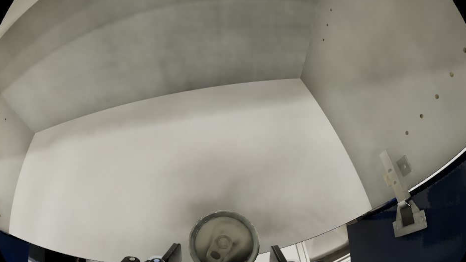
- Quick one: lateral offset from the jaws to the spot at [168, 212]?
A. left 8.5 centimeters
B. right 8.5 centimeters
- A. left 8.5 centimeters
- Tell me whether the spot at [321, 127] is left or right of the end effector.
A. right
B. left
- A. right
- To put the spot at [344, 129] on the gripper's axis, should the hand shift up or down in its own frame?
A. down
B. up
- B. up
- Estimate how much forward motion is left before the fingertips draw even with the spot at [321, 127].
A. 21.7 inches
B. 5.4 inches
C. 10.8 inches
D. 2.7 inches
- B. 5.4 inches
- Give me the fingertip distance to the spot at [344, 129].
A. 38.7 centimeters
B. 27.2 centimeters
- B. 27.2 centimeters
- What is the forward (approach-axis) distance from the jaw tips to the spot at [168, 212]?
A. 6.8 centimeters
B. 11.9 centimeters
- A. 6.8 centimeters
